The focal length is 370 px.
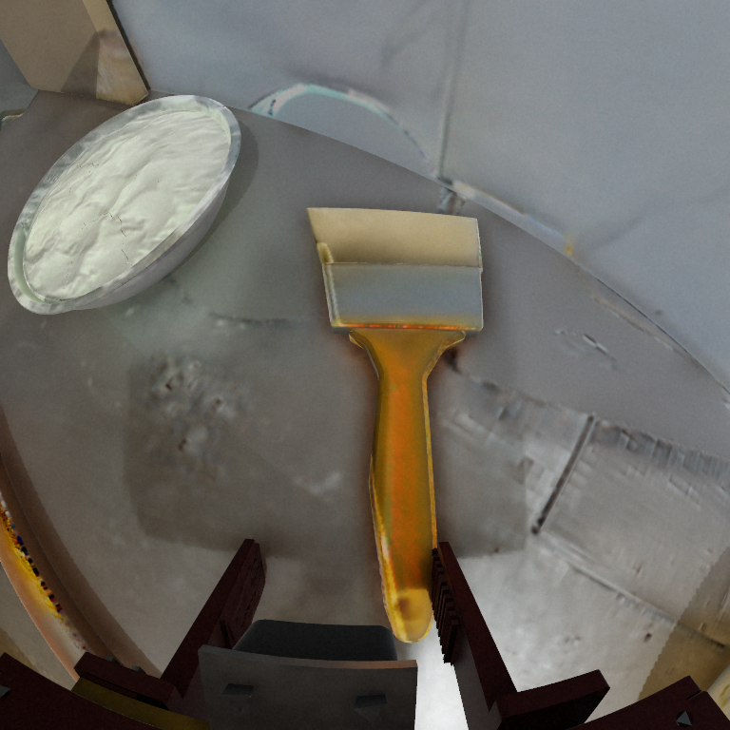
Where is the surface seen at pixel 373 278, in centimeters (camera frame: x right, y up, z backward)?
(0.3, 3.7, -15.6)

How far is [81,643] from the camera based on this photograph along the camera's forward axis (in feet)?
0.316

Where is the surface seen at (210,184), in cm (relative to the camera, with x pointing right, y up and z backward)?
(-7.3, 8.5, -15.0)

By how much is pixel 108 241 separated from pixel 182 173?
0.048m

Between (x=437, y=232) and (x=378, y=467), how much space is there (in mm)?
110

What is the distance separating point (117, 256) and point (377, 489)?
153mm

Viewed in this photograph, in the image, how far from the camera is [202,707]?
0.060 meters

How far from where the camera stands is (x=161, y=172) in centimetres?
14.2

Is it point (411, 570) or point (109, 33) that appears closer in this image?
point (411, 570)

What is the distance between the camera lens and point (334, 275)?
0.515 ft

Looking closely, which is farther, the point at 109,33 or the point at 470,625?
the point at 109,33

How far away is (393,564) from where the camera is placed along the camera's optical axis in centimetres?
12.3

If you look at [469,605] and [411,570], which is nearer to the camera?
[469,605]

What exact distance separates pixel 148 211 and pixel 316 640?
6.96 inches

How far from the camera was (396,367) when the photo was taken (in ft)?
0.476

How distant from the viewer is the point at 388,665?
0.034 meters

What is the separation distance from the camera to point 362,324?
0.151 metres
